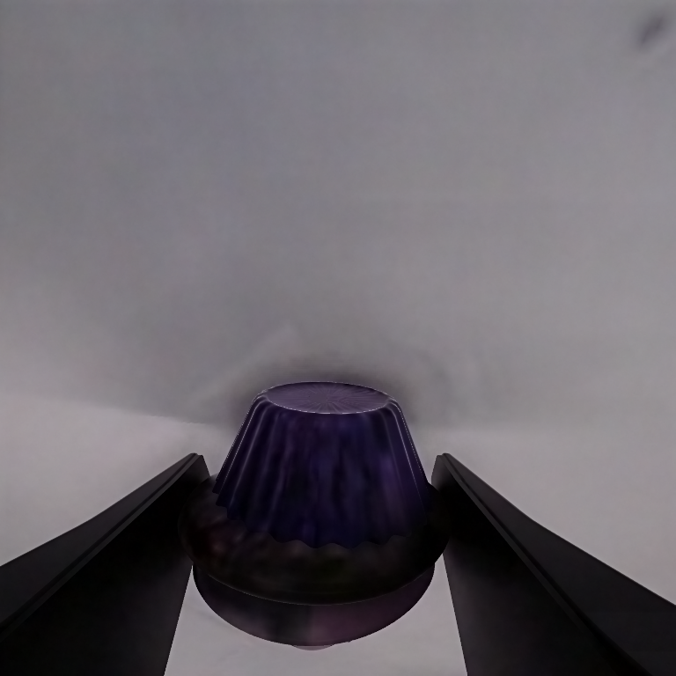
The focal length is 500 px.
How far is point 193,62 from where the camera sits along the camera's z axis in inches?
3.55

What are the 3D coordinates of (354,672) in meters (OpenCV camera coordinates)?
(0.006, 0.123, 0.184)

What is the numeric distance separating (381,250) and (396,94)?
30 mm

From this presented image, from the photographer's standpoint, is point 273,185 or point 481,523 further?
point 273,185

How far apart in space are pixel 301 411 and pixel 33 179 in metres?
0.072

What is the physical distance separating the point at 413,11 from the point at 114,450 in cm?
12.3

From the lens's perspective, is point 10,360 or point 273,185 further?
point 10,360

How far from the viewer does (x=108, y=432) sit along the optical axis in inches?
5.18

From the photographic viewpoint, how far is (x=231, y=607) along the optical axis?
8.5 cm

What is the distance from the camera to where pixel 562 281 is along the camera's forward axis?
0.109m

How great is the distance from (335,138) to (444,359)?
2.19 inches

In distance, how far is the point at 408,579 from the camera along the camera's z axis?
0.274ft

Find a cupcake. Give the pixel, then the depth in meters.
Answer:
[364, 518], 0.085 meters

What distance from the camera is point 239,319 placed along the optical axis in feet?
0.377

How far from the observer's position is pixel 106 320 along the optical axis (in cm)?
11.6

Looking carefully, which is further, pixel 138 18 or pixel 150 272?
pixel 150 272

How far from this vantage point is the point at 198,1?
0.086m

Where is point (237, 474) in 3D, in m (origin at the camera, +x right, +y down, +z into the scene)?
(-0.019, 0.025, 0.092)
